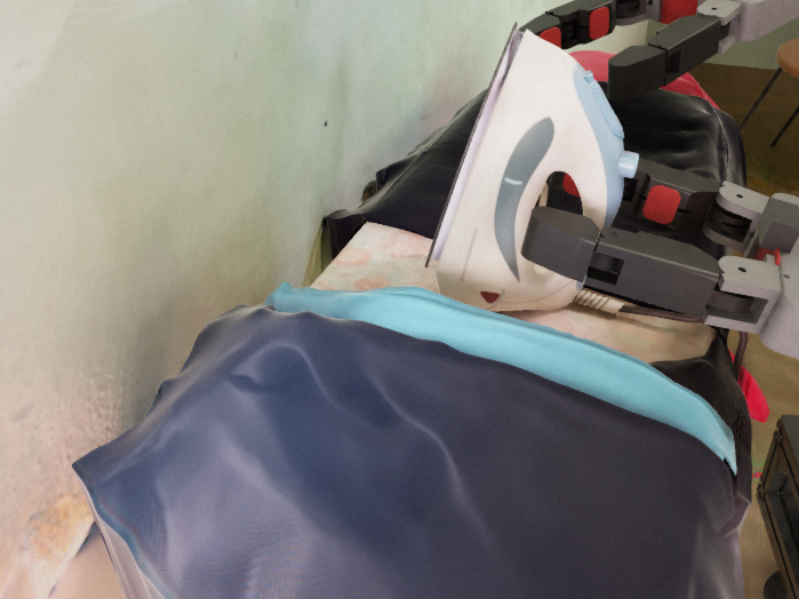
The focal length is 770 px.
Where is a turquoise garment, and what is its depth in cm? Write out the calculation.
Position in the image: (657, 397)
Opposite edges: (334, 290), (732, 432)
Apparent size = √((732 − 334)² + (432 − 290)²) = 423 px
Physical size ≈ 32.1 cm
Distance = focal length × physical size ÷ apparent size = 770 × 32.1 ÷ 423 = 58.4 cm
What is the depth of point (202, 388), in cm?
54.5
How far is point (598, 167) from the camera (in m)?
0.62
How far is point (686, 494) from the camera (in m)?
0.51
